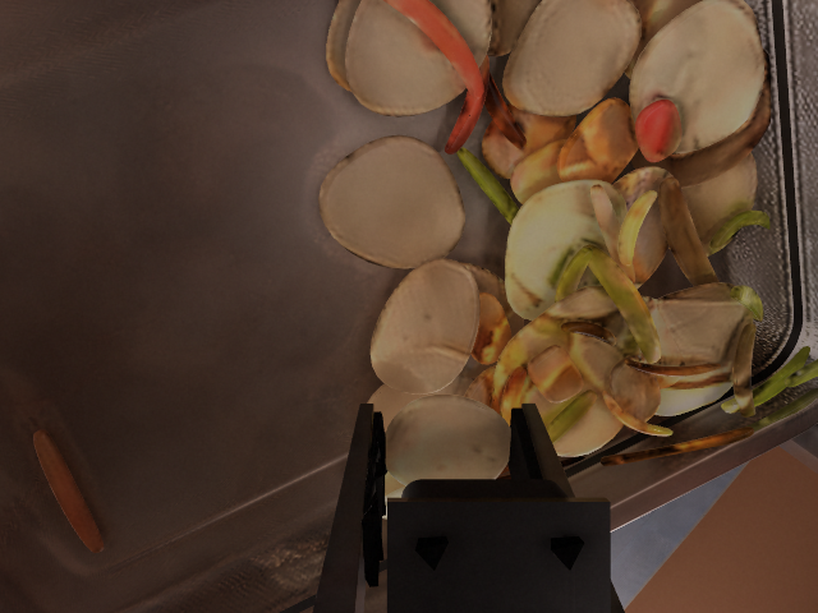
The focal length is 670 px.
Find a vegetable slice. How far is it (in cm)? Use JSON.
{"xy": [409, 220], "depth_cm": 21.9}
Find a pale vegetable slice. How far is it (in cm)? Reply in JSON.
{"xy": [693, 152], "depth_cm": 22.6}
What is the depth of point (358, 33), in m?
0.188
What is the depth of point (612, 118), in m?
0.214
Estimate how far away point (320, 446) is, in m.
0.246
